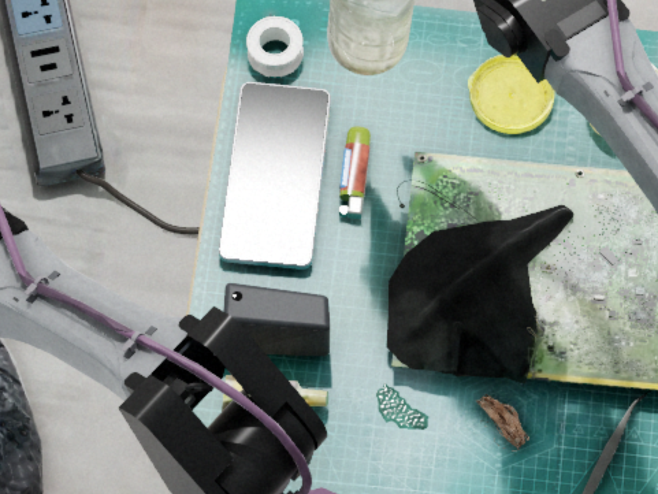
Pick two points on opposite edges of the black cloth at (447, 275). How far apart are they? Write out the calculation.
Real size ≈ 10.9 cm
Edges: (401, 262), (531, 299)
Apparent size = √((531 − 401)² + (299 − 262)²) = 135 px
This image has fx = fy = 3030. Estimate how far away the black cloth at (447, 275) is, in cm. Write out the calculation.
Distance = focal length × real size ÷ apparent size = 3030 × 10.9 ÷ 135 = 244.6 cm
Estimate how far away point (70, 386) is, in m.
2.65
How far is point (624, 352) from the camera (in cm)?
242.4
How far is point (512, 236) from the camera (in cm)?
245.3
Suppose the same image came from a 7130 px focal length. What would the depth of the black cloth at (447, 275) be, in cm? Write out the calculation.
Distance = focal length × real size ÷ apparent size = 7130 × 10.9 ÷ 135 = 575.7 cm
